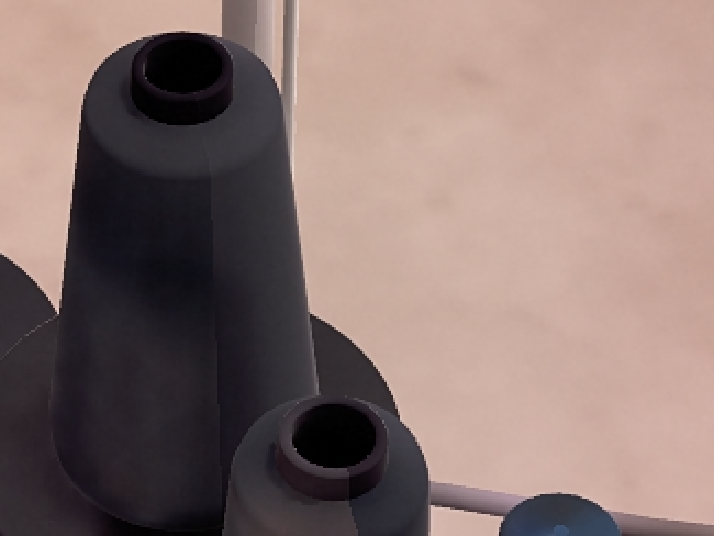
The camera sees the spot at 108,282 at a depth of 1.36 m.
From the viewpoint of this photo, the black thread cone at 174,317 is 1.36 m away.
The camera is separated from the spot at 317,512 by 1.24 m.
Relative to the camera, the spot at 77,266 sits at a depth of 1.37 m.
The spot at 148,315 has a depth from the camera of 1.36 m.
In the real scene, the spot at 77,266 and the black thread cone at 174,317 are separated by 0.03 m, point to point.
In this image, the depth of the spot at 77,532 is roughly 1.42 m.
